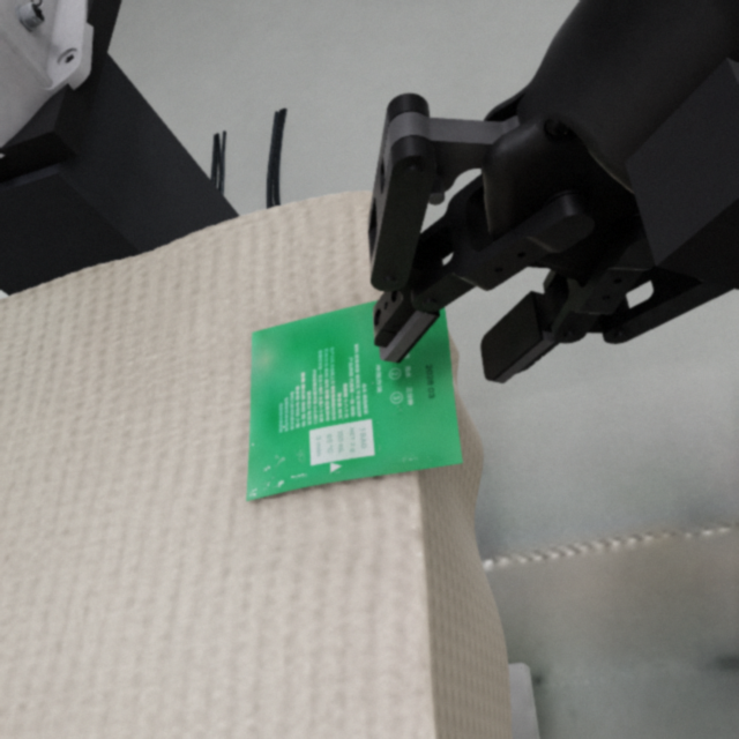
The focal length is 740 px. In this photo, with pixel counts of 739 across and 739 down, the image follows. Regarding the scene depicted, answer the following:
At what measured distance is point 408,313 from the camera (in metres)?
0.262

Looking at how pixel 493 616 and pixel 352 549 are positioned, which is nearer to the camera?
pixel 352 549

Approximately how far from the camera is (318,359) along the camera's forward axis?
0.329 m

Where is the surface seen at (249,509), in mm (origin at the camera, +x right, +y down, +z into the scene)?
(-51, 59, 312)

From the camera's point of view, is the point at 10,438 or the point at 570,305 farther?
the point at 10,438

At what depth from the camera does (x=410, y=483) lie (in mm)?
291

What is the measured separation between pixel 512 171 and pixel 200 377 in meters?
0.208

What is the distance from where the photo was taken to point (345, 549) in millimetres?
287

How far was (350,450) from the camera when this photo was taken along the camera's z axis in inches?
11.87

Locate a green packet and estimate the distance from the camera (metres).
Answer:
[364,415], 0.306 metres

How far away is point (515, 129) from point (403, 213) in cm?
3.8

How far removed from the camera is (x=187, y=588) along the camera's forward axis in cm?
30.5

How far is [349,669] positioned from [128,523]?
12.8 cm

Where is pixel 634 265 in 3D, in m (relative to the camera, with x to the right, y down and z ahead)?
(0.080, -0.032, 0.223)

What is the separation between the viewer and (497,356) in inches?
11.72

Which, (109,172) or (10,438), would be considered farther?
(109,172)

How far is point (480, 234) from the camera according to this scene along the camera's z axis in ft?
0.781

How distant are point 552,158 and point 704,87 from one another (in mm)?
71
